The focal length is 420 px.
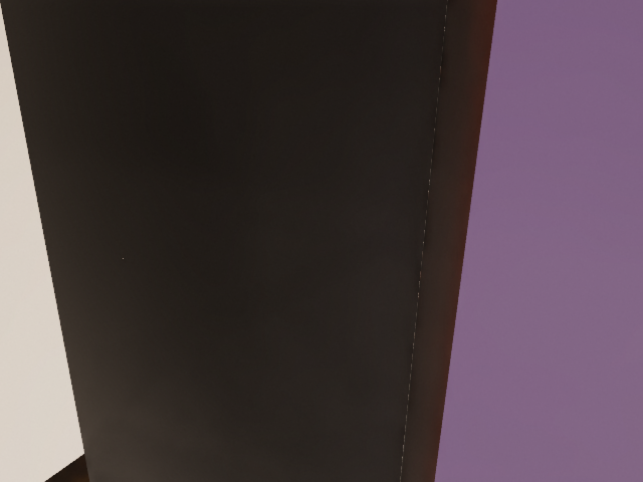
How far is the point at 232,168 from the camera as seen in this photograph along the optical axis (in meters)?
1.024

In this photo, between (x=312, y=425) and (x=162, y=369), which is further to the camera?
(x=162, y=369)

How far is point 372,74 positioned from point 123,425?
1560 mm

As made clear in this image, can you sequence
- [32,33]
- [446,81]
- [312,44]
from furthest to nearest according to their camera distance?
[32,33] > [312,44] > [446,81]

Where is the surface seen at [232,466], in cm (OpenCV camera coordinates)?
(-28.3, 71.9, 133.3)

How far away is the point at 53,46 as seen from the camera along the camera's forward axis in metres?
1.238

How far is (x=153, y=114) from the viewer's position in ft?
3.642

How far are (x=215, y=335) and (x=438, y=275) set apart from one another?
0.700 m

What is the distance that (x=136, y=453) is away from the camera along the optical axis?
161.2cm

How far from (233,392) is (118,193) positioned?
688 mm

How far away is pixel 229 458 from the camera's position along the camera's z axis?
133.0cm

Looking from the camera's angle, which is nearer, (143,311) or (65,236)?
(143,311)

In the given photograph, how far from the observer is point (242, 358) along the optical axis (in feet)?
3.876

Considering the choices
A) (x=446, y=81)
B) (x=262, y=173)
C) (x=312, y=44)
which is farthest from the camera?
(x=262, y=173)

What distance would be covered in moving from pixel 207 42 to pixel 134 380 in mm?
1154

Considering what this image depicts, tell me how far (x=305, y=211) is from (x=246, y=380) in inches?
21.88

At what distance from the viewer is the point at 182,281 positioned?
1224 millimetres

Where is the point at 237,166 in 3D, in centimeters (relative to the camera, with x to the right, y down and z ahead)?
(-20.3, -18.2, 101.5)

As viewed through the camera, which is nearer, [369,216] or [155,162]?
[369,216]

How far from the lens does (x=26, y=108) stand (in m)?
1.385

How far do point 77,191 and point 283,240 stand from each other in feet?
2.625

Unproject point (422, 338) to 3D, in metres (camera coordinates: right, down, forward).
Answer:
(0.212, 0.205, 0.868)

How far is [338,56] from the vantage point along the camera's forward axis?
0.821 meters
